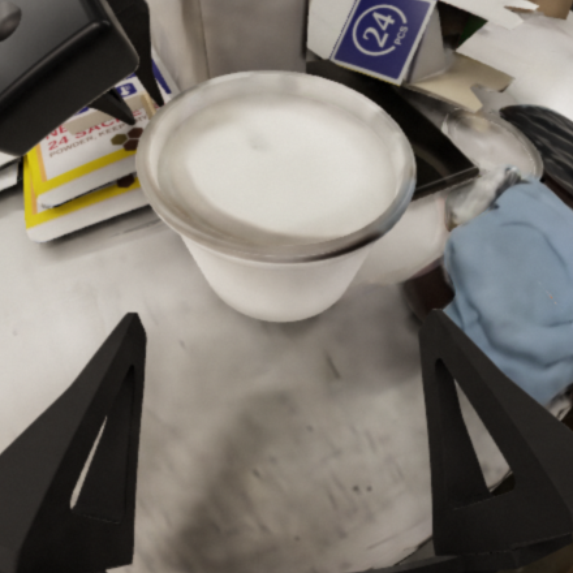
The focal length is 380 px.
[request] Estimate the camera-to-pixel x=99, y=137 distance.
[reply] Its depth is about 18.7 cm.
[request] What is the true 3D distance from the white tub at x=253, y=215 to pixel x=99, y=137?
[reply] Roughly 14.0 cm.
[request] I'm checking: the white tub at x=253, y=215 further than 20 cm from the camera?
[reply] nope
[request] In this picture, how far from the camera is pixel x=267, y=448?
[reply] 13.8 cm, roughly.
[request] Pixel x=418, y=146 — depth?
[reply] Its depth is about 21.8 cm.
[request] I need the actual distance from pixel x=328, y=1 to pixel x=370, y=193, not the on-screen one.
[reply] Estimated: 24.7 cm.
